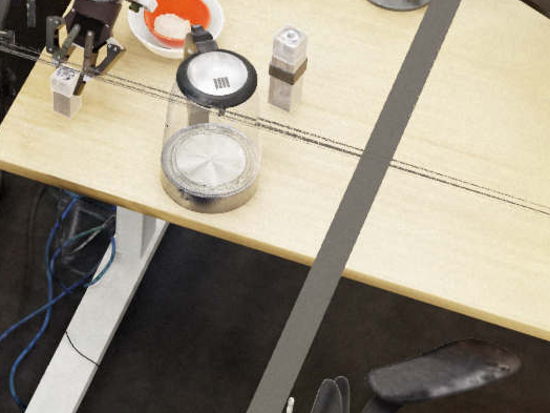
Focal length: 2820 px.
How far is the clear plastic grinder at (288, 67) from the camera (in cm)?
467.5
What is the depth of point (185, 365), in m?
5.198
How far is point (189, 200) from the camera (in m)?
4.397
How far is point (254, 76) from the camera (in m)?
4.293
